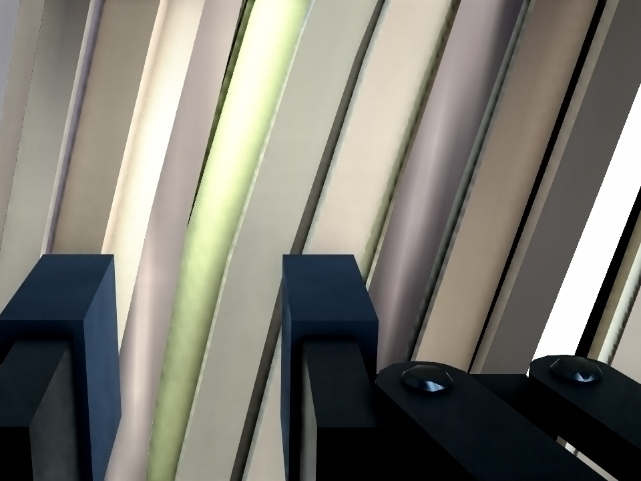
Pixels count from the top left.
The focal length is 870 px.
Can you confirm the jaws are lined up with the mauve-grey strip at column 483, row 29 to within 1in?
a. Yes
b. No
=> b
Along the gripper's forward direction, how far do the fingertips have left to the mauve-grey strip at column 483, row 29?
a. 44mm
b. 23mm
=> a
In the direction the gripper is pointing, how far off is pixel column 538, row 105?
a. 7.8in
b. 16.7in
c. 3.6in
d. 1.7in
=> d
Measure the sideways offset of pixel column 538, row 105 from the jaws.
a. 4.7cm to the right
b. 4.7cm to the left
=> a
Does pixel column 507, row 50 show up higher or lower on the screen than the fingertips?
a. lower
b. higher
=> b
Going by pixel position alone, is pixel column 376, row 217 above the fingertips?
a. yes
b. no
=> a
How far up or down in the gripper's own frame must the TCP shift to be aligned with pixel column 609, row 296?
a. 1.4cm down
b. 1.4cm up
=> a
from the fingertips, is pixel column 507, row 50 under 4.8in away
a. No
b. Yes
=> b
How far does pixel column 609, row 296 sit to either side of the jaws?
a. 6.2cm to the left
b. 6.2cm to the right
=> b
